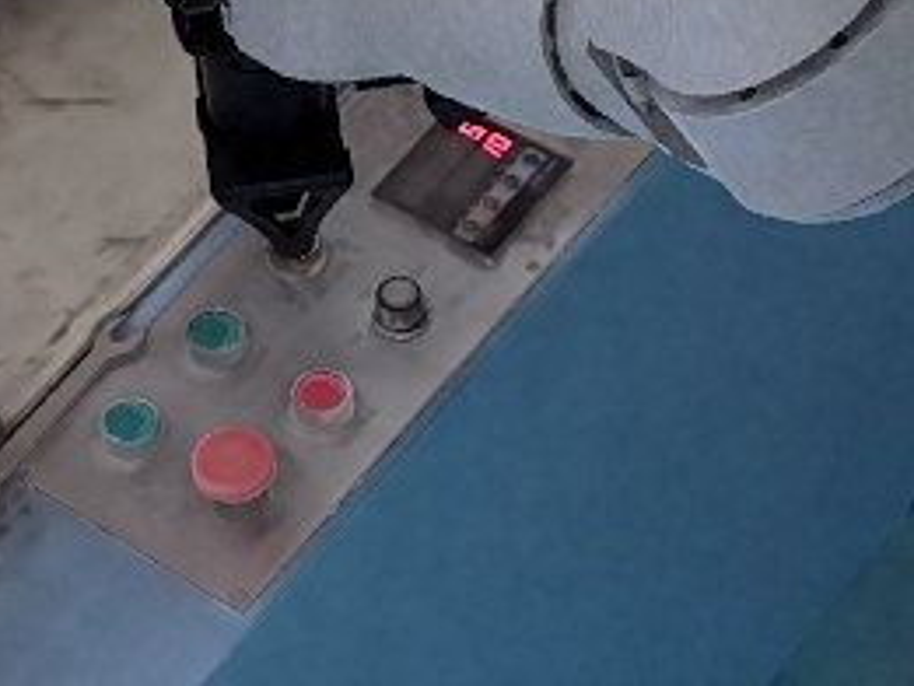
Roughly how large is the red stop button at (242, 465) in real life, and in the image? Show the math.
Actual size ≈ 3.9 cm
Edges: (192, 465), (275, 465)
Apparent size = 275 - 192 = 83 px
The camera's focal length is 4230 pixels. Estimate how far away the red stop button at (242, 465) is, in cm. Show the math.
Distance from the camera = focal length × actual size / apparent size = 4230 × 3.9 / 83 = 198.8 cm
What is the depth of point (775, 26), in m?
1.49
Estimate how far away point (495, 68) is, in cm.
165.9
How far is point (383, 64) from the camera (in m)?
1.77
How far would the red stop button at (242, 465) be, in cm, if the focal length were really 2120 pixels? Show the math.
Distance from the camera = focal length × actual size / apparent size = 2120 × 3.9 / 83 = 99.6 cm
